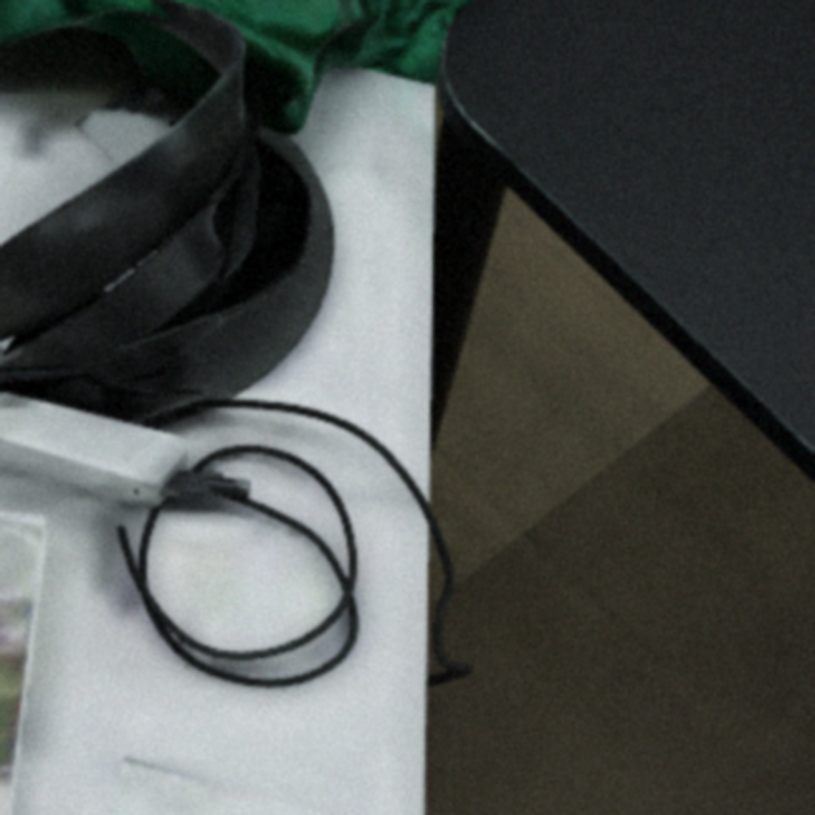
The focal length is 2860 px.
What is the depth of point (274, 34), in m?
1.26
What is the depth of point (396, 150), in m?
1.33
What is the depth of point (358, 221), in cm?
131.5
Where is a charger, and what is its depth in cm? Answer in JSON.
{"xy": [3, 421], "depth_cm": 123.3}
